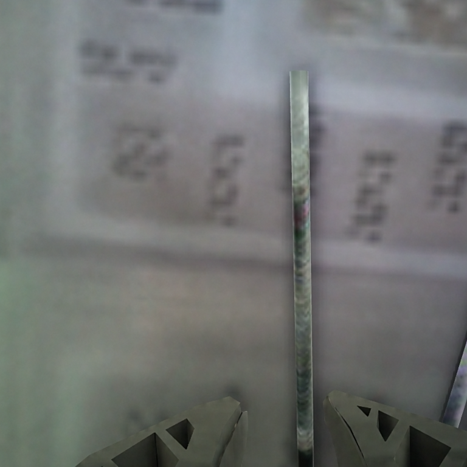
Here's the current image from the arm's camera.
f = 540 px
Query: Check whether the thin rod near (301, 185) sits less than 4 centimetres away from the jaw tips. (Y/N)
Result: N
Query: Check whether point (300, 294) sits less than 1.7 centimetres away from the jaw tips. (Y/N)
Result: N
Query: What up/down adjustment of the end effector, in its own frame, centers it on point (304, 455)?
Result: down 3.0 centimetres
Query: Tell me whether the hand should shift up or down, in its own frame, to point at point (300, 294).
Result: up
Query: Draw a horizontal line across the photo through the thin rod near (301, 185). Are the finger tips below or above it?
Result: below
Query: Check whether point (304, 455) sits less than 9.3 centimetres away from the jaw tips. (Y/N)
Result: Y
